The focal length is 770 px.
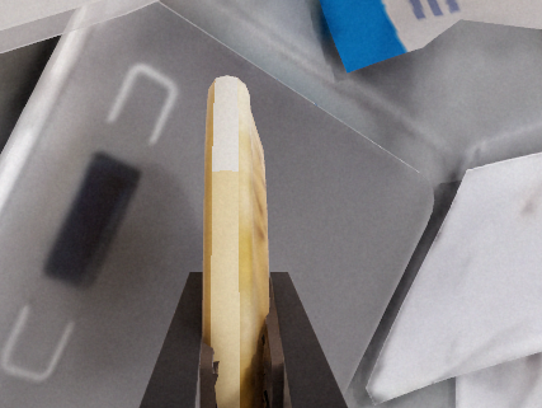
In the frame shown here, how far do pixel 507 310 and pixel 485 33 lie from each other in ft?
0.39

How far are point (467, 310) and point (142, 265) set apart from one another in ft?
0.51

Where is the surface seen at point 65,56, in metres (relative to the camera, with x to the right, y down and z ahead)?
(-0.059, -0.042, 0.216)

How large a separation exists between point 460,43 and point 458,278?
97 mm

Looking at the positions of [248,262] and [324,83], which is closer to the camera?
[248,262]

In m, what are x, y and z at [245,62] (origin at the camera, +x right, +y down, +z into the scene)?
(-0.008, -0.045, 0.247)

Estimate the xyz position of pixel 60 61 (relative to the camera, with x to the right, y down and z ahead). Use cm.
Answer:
(-6.0, -4.1, 21.6)

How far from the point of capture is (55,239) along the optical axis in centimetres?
22.2

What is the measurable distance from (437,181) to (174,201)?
0.439 feet

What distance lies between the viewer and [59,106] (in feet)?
0.70

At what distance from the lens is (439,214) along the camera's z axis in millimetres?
333

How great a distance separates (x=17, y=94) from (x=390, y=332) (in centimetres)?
17.6

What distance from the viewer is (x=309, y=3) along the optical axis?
0.28 m

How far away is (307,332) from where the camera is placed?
133 mm

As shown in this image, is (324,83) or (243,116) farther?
(324,83)

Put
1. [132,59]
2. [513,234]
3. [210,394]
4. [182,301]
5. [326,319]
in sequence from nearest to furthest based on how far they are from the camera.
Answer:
[210,394], [182,301], [132,59], [326,319], [513,234]

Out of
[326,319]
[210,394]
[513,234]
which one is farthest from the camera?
[513,234]

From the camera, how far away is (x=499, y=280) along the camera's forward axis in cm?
33.4

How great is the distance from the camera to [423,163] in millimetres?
322

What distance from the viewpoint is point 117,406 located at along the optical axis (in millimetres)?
244

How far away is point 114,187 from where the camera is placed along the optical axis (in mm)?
229

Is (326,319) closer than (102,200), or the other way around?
(102,200)

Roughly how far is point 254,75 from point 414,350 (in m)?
0.14
